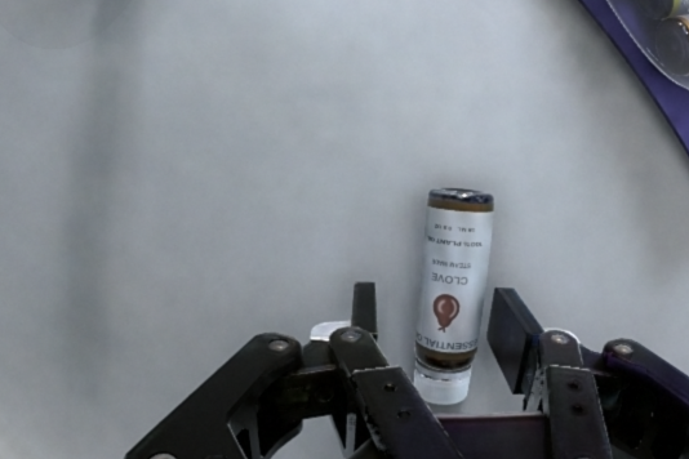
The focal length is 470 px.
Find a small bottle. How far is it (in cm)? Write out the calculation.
Pixel: (463, 266)
Opposite edges: (445, 371), (462, 188)
Size in the image = √((462 - 445)² + (371 - 188)²) = 184 px
Actual size ≈ 6.4 cm
Distance = focal length · actual size / size in the image = 470 · 6.4 / 184 = 16.3 cm
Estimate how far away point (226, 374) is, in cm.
10.2
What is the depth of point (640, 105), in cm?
16.4
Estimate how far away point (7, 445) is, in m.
0.208
